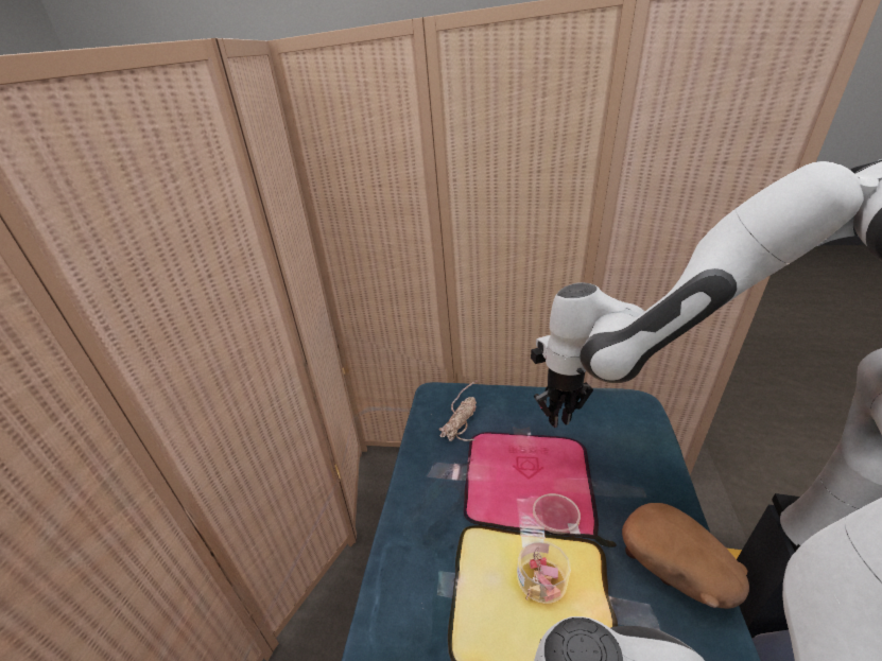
Tell me which of the brown plush toy and the pink towel at (509,467) is more distant from the lens. Answer in a sentence.
Seen from the camera, of the brown plush toy and the pink towel at (509,467) the further one is the pink towel.

24 centimetres: is the brown plush toy wider than that? (Y/N)
N.

